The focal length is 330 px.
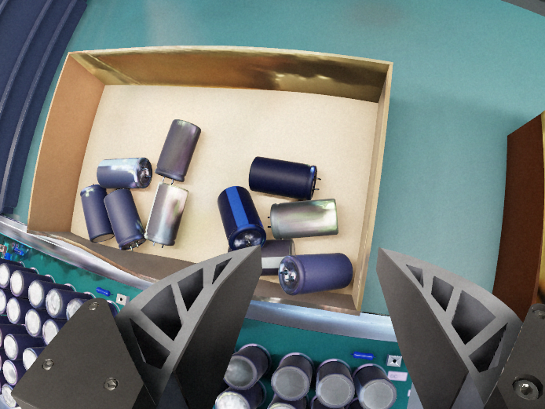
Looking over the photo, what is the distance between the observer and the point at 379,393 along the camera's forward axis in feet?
0.80

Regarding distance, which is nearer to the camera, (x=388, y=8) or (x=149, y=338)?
(x=149, y=338)

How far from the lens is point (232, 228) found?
0.932 ft

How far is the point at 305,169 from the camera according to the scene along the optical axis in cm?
30.4

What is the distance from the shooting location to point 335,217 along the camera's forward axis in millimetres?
292

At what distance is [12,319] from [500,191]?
2.056 feet

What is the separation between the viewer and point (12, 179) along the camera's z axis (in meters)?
0.41

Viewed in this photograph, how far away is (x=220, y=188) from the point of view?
1.157ft

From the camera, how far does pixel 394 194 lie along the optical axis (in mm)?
323

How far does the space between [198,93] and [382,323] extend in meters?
0.34

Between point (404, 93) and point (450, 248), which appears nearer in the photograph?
point (450, 248)

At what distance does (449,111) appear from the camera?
12.68 inches

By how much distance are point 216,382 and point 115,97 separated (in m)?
0.42

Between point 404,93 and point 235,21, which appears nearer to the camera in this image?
point 404,93

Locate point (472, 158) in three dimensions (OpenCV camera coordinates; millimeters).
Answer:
(219, -53, 311)

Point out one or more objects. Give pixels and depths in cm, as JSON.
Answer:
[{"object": "shiny grey-green capacitor", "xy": [312, 224], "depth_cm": 29.6}, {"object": "purple-blue capacitor", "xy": [321, 273], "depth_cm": 27.2}, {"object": "dark blue capacitor", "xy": [236, 228], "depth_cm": 28.2}]

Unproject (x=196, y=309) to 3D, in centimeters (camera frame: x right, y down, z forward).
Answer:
(-1.9, 2.5, 7.5)

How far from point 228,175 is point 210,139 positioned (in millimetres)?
49
